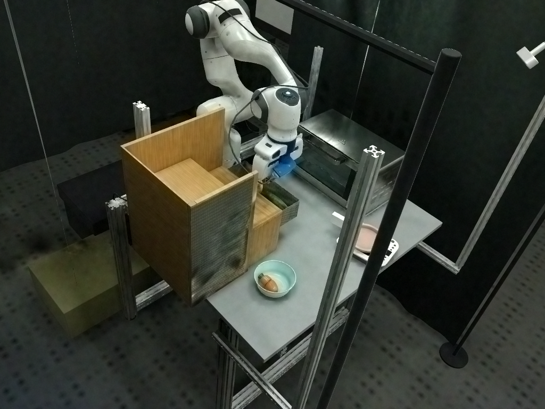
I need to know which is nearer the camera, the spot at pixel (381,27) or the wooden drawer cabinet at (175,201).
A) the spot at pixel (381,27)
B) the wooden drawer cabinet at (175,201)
B
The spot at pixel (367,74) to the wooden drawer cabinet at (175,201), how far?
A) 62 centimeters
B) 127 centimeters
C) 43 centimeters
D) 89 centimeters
B
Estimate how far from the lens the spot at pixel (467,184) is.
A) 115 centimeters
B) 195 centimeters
B
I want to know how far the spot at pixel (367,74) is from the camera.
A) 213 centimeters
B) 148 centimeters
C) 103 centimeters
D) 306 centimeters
A
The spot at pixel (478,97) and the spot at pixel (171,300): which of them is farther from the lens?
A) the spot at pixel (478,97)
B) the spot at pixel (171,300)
B
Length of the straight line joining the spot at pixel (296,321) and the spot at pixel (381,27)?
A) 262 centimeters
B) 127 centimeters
B
